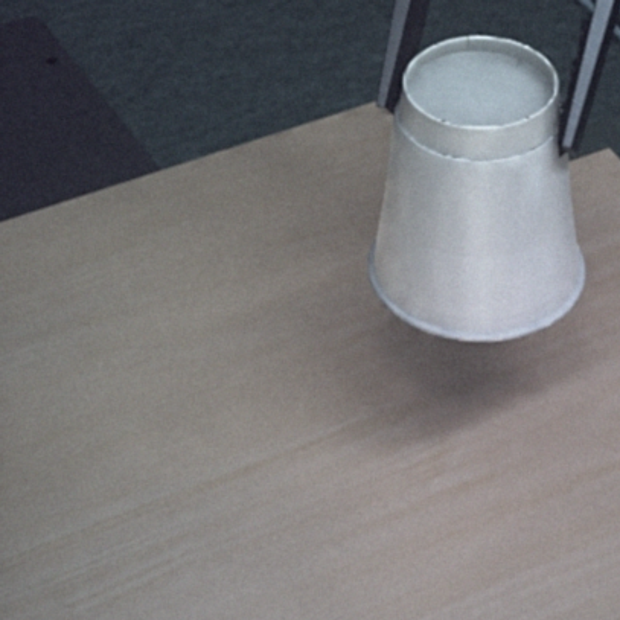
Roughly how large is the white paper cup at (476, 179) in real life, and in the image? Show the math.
Real span: about 11.7 cm
Edges: (476, 36), (476, 340)
Apparent span = 340 - 36 = 304 px
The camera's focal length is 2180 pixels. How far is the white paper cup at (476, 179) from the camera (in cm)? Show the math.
Depth = focal length * real span / apparent span = 2180 * 11.7 / 304 = 83.9 cm
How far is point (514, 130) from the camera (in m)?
0.800
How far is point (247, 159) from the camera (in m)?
1.023
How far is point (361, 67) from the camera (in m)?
2.322
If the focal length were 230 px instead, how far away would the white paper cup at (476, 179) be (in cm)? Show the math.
Depth = focal length * real span / apparent span = 230 * 11.7 / 304 = 8.9 cm
